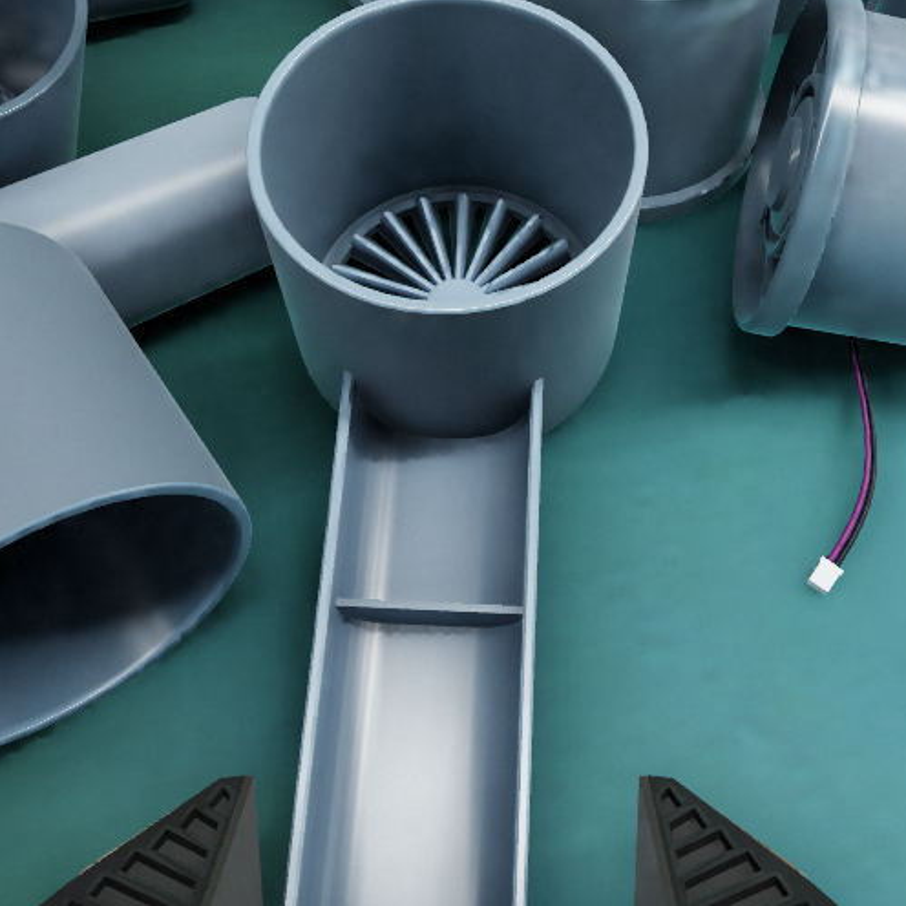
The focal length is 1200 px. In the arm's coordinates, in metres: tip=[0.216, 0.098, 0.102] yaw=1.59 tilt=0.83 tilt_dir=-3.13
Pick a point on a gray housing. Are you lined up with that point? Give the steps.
Gray housing: pixel (338, 152)
Going straight down, the gripper lands at: (452, 872)
Offset right in the image ≈ -0.022 m
Offset up in the image ≈ 0.117 m
Image right, in the arm's axes = (cos(yaw), sin(yaw)) = (cos(1.59), sin(1.59)) = (-0.019, 1.000)
Image up, in the arm's axes = (-sin(yaw), cos(yaw)) = (-1.000, -0.019)
Move = offset right × image right + offset up × image up = -0.022 × (-0.019, 1.000) + 0.117 × (-1.000, -0.019) = (-0.117, -0.024) m
Goal = tip + move = (0.216, 0.098) + (-0.117, -0.024) = (0.099, 0.074) m
Distance to move = √((-0.117)² + (-0.024)²) = 0.119 m
Lined up (within 0.02 m)? 0.119 ≥ 0.02, so no
